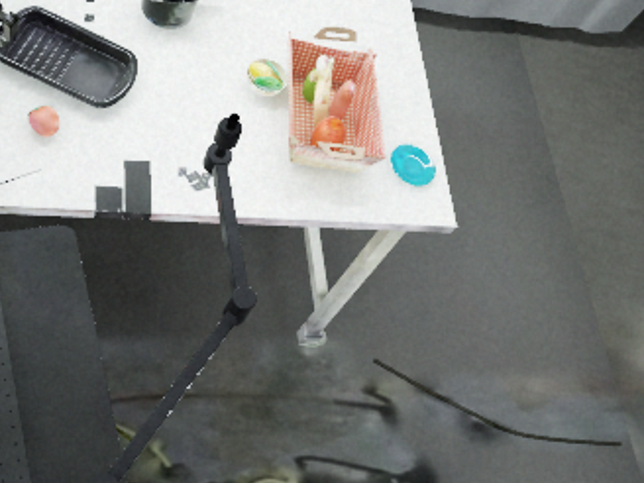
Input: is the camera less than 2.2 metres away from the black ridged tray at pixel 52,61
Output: yes
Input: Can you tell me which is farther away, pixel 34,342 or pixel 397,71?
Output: pixel 397,71
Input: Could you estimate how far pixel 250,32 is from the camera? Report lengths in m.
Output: 1.87 metres
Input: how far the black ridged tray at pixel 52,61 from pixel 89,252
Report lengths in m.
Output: 0.78 metres
